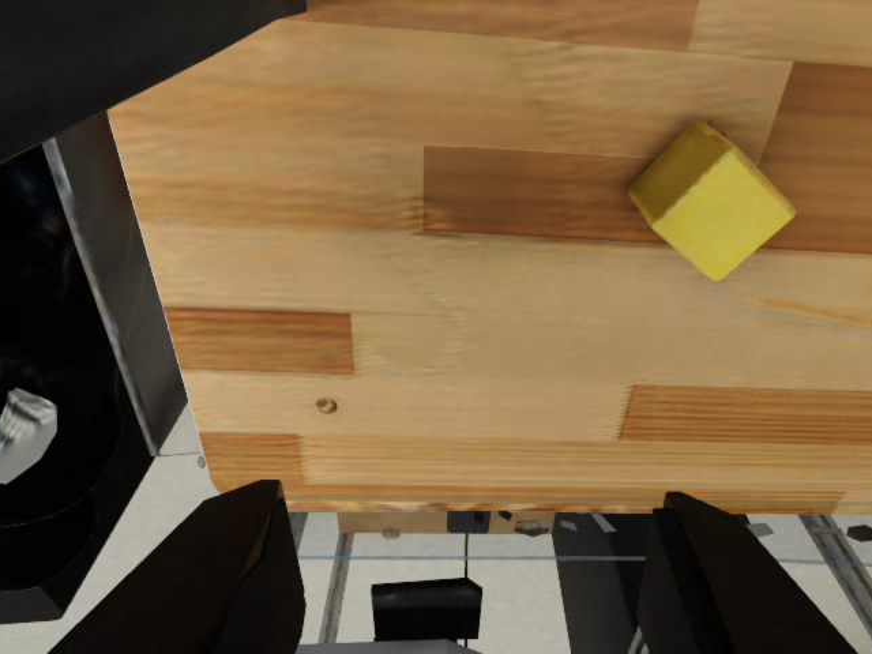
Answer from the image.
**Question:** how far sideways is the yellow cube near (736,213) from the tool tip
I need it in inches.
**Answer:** Something like 2.8in right.

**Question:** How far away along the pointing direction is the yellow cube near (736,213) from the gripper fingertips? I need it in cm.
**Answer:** 9.3cm from the fingertips.

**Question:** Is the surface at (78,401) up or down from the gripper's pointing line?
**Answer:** Go down.

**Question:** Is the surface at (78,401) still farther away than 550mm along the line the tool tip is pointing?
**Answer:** No

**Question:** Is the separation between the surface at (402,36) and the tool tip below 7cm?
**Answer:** No

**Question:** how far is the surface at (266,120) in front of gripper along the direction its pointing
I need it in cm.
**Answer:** Approx. 11.3cm.

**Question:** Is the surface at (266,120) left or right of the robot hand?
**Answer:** Left for the surface at (266,120).

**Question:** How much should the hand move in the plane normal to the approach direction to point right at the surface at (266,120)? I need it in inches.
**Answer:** Move the gripper 2.5in left and 2.0in up.

